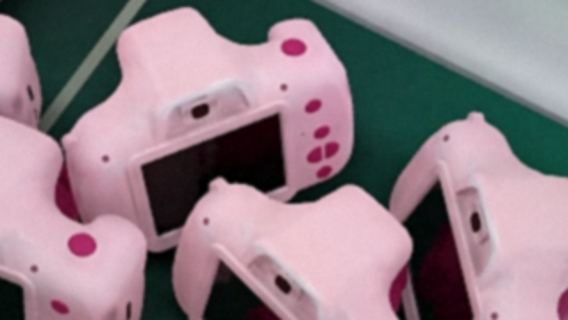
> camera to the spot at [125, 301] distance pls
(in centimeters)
approximately 33.4 centimetres
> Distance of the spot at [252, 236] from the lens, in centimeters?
approximately 32.3 centimetres
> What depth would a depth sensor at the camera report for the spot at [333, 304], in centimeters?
approximately 31.0 centimetres
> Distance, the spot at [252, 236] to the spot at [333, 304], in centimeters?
approximately 2.8 centimetres
